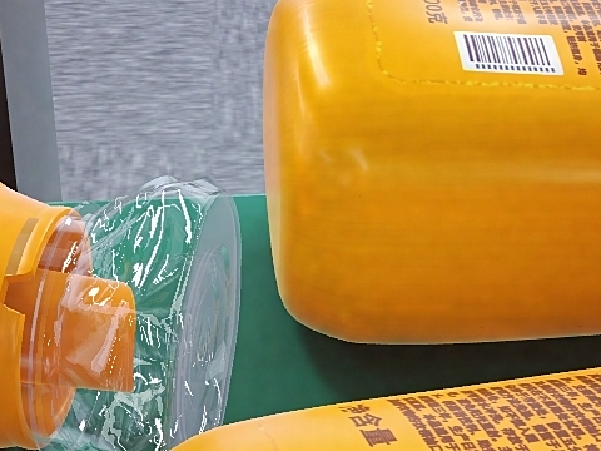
From where the picture was taken, the spot at [467, 129] is about 28 cm away.
Measured in 3D, the distance from the clear bottle cap at [134, 385] to the spot at [415, 341] is 9 cm.
The straight-line distance between the spot at [92, 174] and the spot at [388, 401] is 161 cm.
